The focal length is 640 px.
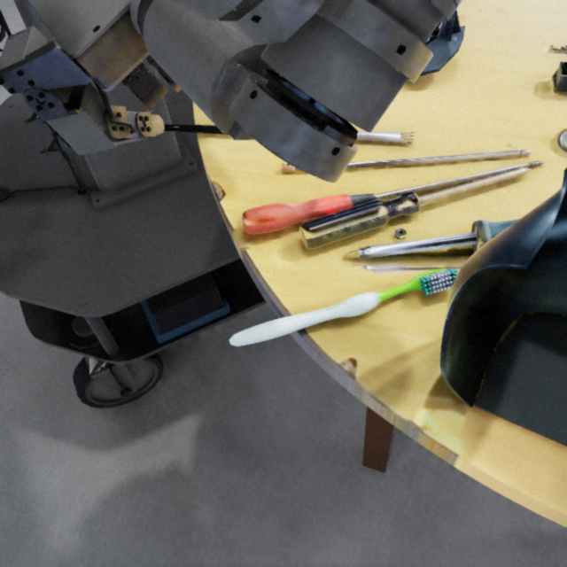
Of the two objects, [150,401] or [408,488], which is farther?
[150,401]

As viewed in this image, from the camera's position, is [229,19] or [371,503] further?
[371,503]

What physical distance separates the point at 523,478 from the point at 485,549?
81.8 centimetres

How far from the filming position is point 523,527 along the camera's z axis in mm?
1110

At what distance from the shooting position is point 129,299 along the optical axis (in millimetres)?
927

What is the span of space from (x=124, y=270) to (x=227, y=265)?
0.222 meters

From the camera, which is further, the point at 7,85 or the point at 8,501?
the point at 8,501

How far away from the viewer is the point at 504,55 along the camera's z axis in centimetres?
59.5

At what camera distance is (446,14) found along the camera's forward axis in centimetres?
26.3

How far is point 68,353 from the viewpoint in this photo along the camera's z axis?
1376mm

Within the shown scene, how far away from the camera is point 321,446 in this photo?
121.9 cm

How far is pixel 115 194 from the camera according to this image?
1.030 meters

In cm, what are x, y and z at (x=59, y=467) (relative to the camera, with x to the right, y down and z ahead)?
(-42.8, 35.2, 123.4)

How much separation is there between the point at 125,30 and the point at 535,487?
1.199 feet

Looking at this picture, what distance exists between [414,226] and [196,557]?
2.812 ft

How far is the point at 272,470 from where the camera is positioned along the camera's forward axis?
1199mm

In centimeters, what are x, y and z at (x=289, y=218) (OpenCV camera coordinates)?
(0.4, -4.9, 48.5)

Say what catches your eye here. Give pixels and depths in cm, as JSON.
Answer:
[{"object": "red handled screwdriver", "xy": [279, 221], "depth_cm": 48.3}, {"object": "black handled paintbrush", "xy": [398, 135], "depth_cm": 53.8}, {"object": "thin silver metal rod", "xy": [515, 152], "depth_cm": 51.9}, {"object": "large screwdriver", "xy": [485, 230], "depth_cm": 44.9}]
